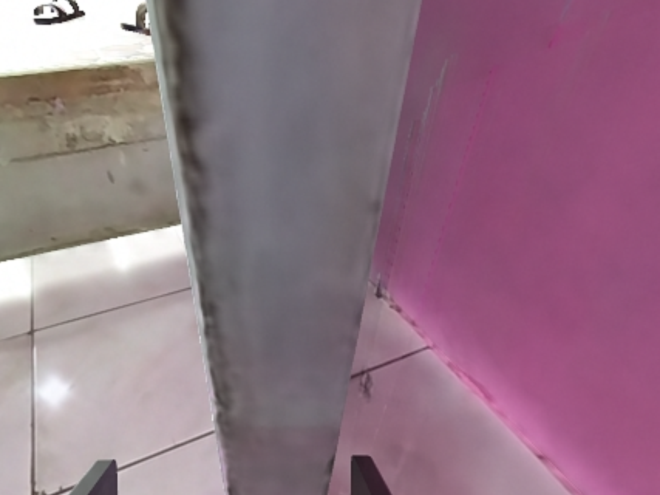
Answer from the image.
how far the spot at pixel (178, 175) from the door at (258, 27)
=> 26 millimeters.
i need the depth for the door at (258, 27)
=> 59 millimeters.
What's the depth of the spot at pixel (178, 175) in this frame?
=> 69 millimeters.
